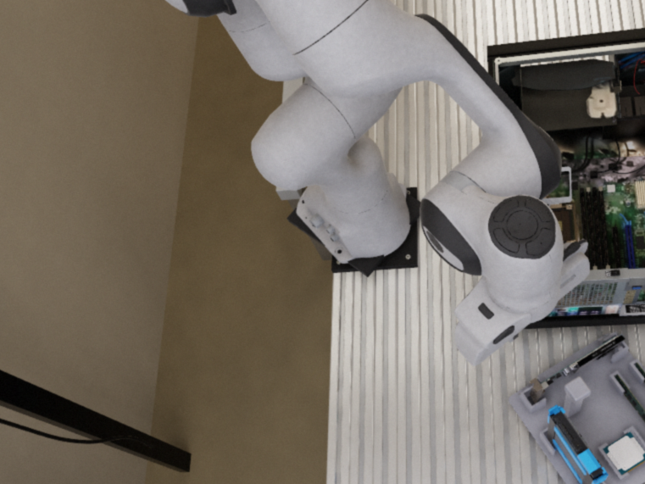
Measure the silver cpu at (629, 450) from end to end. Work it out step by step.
Real size ≈ 5.0 cm
Endpoints: (612, 462), (639, 444)
Size in the image = √((639 − 612)² + (462 − 444)²) = 32 px
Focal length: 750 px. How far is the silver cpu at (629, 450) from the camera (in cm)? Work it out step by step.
Depth = focal length × real size / size in the image = 750 × 5.0 / 32 = 117.2 cm
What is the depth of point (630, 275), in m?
1.093
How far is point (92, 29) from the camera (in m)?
2.052
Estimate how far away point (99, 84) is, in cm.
207.0
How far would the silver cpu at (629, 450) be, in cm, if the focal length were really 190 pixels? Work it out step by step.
Depth = focal length × real size / size in the image = 190 × 5.0 / 32 = 29.7 cm
